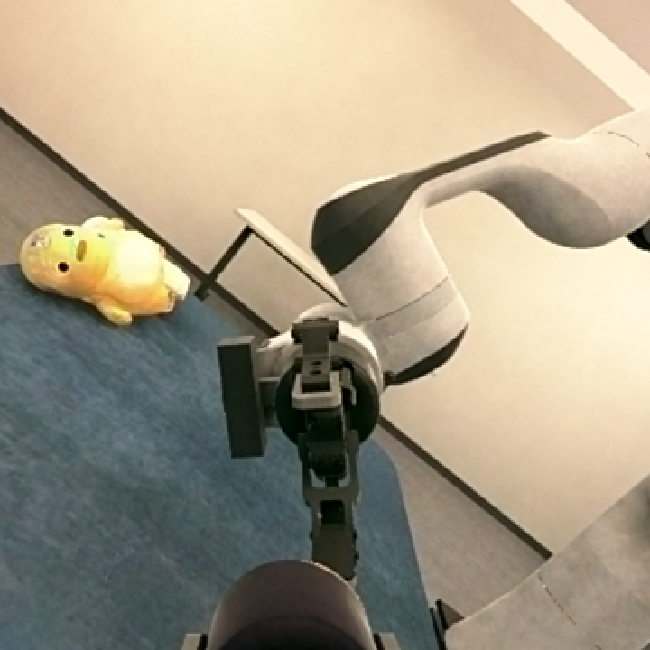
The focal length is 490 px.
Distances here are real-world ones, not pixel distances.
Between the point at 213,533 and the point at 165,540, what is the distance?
64mm

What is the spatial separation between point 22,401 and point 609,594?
617 mm

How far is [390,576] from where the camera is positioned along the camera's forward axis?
659 mm

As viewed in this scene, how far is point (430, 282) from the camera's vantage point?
43.3 centimetres

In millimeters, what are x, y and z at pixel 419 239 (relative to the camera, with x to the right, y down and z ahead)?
(77, -74, 433)

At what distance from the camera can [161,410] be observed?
58.2cm

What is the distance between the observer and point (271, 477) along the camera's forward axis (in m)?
0.644

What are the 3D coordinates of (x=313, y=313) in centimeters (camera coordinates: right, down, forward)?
(-1.6, -1.1, 47.0)

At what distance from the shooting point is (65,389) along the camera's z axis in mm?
486

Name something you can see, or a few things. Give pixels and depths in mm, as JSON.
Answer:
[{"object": "yellow plush toy", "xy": [136, 284], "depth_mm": 640}]

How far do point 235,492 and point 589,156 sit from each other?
1.634 ft

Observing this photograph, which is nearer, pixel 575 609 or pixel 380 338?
pixel 380 338

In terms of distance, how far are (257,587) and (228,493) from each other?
0.405m

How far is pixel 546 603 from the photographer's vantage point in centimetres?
57.5

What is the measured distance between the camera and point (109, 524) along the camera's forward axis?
1.285ft

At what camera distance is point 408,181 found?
1.432 feet
